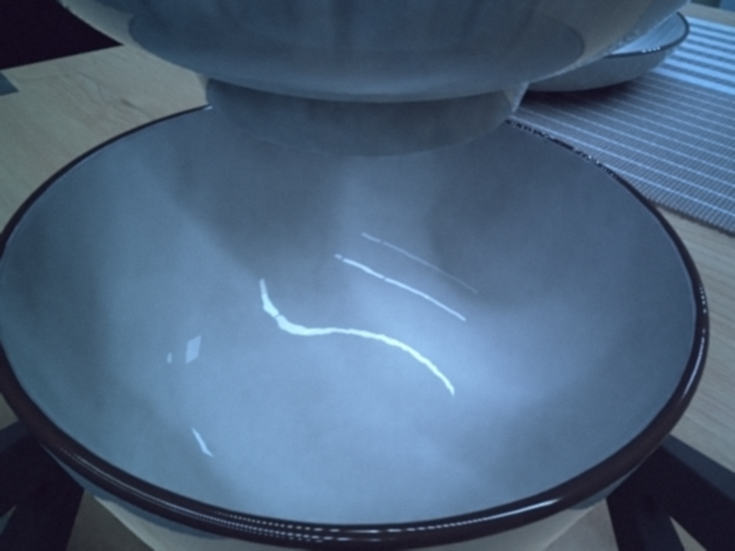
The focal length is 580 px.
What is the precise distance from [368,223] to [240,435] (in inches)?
2.61

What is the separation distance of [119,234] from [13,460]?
2.09 inches

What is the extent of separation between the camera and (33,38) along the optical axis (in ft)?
3.780

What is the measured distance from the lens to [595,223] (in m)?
0.122

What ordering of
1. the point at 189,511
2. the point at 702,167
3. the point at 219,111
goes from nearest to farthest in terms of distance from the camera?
the point at 189,511
the point at 219,111
the point at 702,167

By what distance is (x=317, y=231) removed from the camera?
0.518 ft

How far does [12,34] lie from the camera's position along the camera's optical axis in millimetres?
1118

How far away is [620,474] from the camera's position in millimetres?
64

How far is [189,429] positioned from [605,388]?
0.272 ft

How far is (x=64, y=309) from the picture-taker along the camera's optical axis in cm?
10.4

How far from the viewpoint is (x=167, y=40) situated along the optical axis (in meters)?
0.056

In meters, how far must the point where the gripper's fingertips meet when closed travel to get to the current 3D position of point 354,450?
0.017

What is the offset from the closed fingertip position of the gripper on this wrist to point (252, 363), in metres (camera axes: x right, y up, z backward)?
(-0.025, 0.007, -0.030)

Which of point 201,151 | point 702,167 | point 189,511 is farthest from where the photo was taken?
point 702,167

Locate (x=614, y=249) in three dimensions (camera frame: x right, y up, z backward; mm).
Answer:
(50, 5, -116)

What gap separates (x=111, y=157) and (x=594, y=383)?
10.7cm

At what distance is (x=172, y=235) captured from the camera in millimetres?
136

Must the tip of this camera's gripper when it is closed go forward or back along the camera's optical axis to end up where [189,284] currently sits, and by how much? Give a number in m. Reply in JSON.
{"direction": "forward", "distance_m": 0.031}

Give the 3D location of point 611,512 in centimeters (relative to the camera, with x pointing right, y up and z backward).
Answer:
(4.5, -4.4, -10.6)

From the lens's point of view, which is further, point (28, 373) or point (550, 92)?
point (550, 92)

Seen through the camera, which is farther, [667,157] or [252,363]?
[667,157]

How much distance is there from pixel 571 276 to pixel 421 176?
4.7cm

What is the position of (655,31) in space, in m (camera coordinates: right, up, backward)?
(0.177, 0.151, -0.355)

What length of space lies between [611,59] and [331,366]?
226 mm

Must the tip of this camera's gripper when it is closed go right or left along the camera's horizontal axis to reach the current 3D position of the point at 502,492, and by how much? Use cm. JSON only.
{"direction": "right", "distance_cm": 2.9}

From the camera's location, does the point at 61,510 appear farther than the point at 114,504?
Yes

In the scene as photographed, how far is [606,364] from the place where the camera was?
0.365 ft
